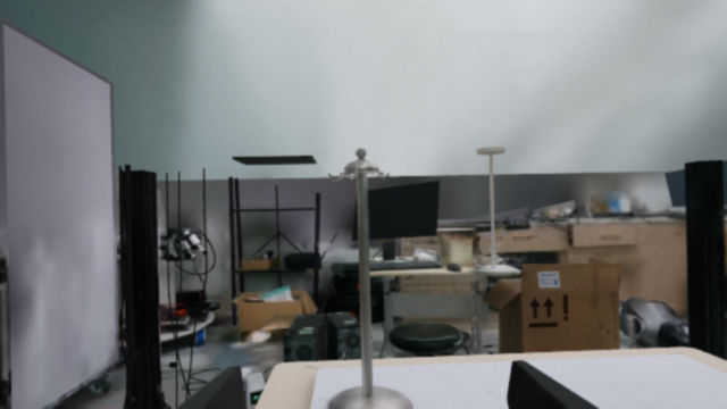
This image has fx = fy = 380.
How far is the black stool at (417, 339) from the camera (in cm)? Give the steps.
Real size ≈ 30.6 cm
Edge pixels: (388, 339), (462, 339)
Size in the image = 462 − 388 = 74 px
Depth = focal length × real size ÷ size in the image = 380 × 30.6 ÷ 74 = 157.1 cm
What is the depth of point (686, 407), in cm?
62.2
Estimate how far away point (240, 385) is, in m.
0.098
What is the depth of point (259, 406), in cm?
69.4
